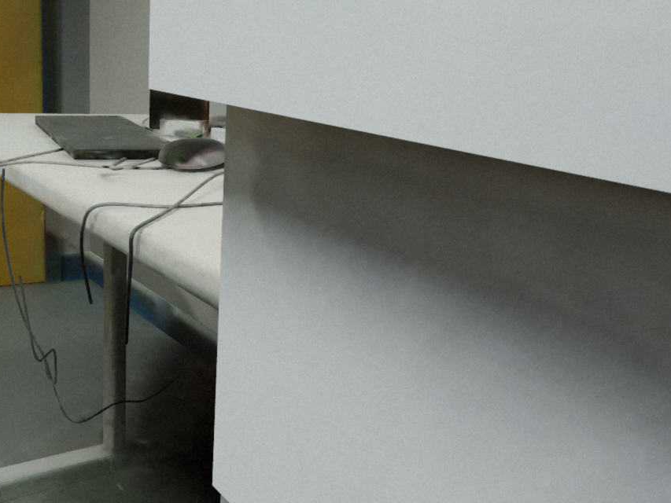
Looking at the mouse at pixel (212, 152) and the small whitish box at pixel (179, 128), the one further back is the small whitish box.
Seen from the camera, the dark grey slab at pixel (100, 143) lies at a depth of 49 inches.
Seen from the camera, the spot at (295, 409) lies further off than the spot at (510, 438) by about 3 inches.
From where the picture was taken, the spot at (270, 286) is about 10 inches away.
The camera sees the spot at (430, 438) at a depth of 8 inches.
